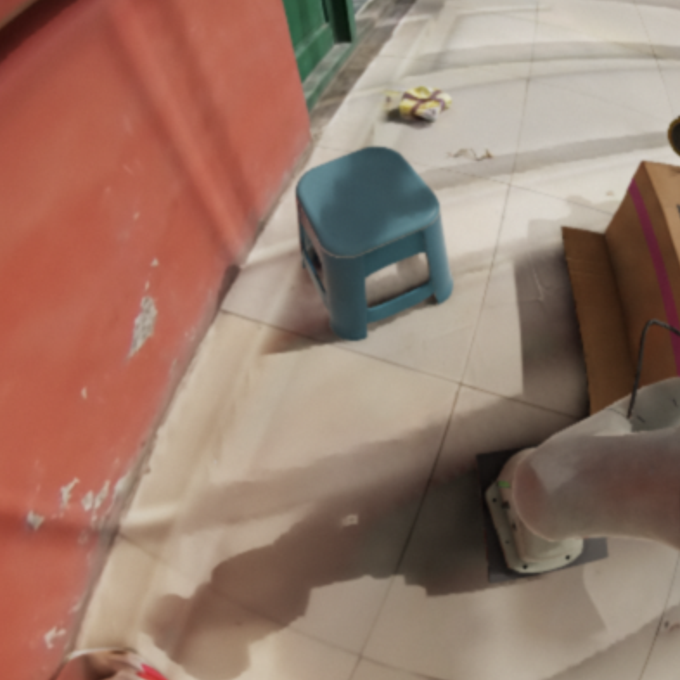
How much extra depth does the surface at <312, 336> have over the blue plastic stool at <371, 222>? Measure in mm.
The gap is 225 millimetres.

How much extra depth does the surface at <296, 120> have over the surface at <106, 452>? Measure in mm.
The gap is 327 millimetres.

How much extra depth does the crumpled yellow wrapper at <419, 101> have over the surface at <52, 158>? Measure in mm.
The gap is 735 millimetres.

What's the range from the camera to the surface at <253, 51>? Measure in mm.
Maybe 815 millimetres.

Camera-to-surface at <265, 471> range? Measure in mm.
879 millimetres.

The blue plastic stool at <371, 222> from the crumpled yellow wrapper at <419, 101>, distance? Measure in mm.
732 millimetres or so.

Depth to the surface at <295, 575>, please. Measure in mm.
Somewhere near 782 millimetres.

